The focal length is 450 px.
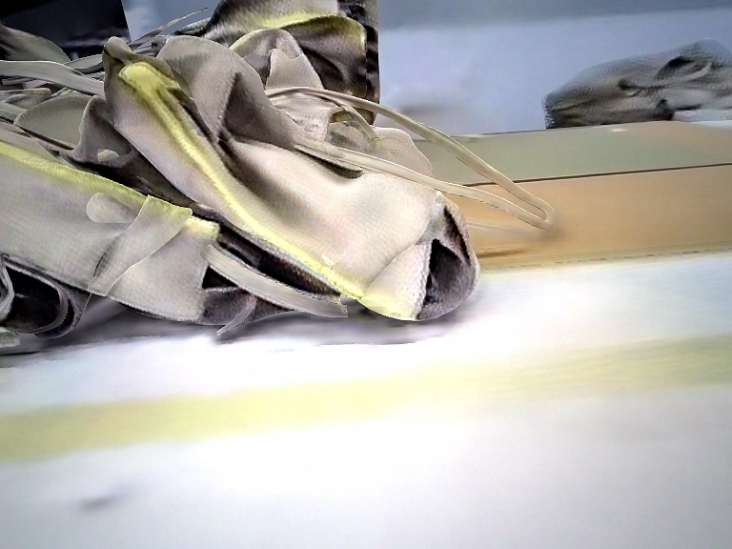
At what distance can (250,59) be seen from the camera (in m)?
0.511

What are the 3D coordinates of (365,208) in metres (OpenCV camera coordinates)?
(0.000, -0.044, 0.299)

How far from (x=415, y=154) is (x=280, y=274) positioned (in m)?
0.268

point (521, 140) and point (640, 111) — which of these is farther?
point (640, 111)

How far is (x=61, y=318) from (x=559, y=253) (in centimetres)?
36.5

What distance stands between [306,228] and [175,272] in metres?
0.087

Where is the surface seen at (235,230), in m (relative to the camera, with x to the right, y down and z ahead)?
(-0.083, -0.028, 0.290)

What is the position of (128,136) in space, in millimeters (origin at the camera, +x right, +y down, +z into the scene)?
(-154, -89, 296)

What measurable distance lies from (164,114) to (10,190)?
0.107 meters

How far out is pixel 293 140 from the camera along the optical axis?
35.1 centimetres

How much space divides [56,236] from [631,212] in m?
0.495

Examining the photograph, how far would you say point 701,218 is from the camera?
0.424 m

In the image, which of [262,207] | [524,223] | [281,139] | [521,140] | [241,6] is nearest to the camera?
[262,207]

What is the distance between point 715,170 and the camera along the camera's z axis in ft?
1.909

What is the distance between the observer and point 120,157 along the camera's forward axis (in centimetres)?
31.8

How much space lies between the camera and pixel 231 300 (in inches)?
11.91

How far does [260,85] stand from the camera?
0.317 metres

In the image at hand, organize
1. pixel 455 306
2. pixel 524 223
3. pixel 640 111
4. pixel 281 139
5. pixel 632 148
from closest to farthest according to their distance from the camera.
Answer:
pixel 455 306
pixel 281 139
pixel 524 223
pixel 632 148
pixel 640 111

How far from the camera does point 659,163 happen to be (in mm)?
636

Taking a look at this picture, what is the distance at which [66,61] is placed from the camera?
2.797 feet

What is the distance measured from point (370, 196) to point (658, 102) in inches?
40.93

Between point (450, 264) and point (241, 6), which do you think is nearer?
point (450, 264)

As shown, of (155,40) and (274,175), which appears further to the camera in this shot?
(155,40)
